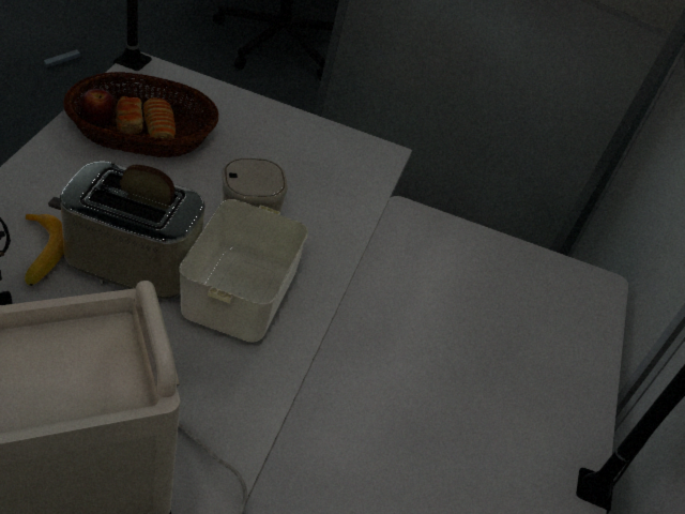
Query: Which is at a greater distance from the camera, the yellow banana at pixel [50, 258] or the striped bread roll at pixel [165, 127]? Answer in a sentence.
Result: Out of the yellow banana at pixel [50, 258] and the striped bread roll at pixel [165, 127], the one further from the camera is the striped bread roll.
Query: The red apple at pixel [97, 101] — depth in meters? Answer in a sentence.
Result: Judging by eye, the red apple at pixel [97, 101] is 1.88 m from the camera.
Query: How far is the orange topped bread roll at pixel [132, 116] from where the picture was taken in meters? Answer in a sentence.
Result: Along the camera's viewing axis, the orange topped bread roll at pixel [132, 116] is 1.91 m out.
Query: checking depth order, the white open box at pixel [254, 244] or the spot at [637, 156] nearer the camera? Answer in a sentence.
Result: Looking at the white open box at pixel [254, 244] and the spot at [637, 156], the camera sits closer to the white open box at pixel [254, 244].
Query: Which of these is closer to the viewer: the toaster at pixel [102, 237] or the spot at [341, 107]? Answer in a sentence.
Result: When the toaster at pixel [102, 237] and the spot at [341, 107] are compared by distance to the camera, the closer is the toaster at pixel [102, 237].
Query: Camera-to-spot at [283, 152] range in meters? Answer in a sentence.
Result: From where the picture was taken, the spot at [283, 152] is about 2.01 m away.
